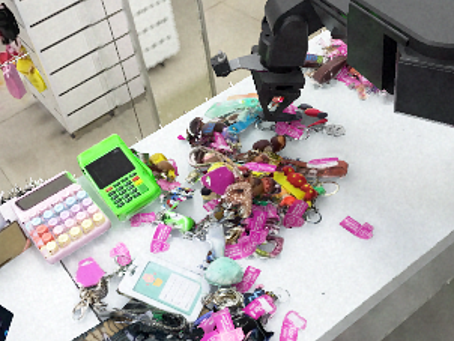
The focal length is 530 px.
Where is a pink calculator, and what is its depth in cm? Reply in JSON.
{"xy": [62, 233], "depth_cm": 81.0}
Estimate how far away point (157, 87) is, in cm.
194.5
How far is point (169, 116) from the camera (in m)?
2.06
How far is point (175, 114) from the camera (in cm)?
207.0
